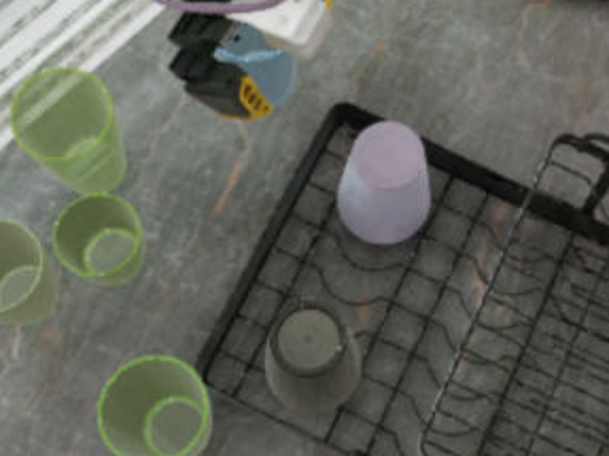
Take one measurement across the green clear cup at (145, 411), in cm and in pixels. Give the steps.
Actual size ≈ 8.8 cm
Opposite edges: (98, 411), (212, 411)
Size in pixels = 212 - 98 = 114 px
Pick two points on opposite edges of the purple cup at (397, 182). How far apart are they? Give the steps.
Actual size ≈ 8.1 cm
Opposite edges: (340, 182), (428, 182)
Size in pixels = 428 - 340 = 88 px
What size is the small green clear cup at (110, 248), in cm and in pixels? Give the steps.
Actual size ≈ 8.3 cm
Opposite edges: (68, 206), (135, 273)
Size in pixels = sqrt((135 - 68)^2 + (273 - 206)^2) = 95 px
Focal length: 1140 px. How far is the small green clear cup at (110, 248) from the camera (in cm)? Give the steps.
Distance from the camera = focal length * actual size / size in pixels = 1140 * 8.3 / 95 = 99.6 cm
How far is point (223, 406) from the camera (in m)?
1.025
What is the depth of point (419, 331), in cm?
106.3
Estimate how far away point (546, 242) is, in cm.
110.4
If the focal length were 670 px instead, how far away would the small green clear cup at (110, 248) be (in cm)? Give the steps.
Distance from the camera = focal length * actual size / size in pixels = 670 * 8.3 / 95 = 58.5 cm
